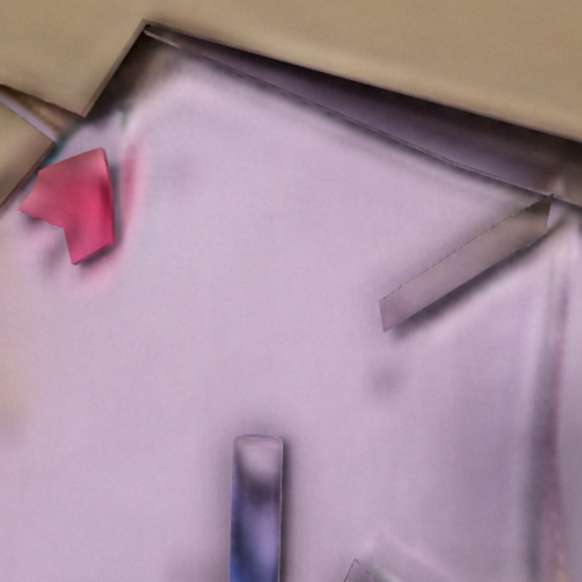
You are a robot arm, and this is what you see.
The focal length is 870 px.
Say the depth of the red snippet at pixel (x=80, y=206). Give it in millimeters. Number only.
143
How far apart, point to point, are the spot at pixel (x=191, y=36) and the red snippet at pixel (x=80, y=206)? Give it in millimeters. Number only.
33
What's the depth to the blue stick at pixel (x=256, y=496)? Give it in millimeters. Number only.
135
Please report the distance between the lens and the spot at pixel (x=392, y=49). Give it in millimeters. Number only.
131
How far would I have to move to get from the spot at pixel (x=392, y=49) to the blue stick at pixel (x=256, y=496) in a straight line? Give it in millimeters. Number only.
71
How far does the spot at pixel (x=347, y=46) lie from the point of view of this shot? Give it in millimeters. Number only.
132
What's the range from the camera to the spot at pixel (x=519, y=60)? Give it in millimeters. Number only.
128
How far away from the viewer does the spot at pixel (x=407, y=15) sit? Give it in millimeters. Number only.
131
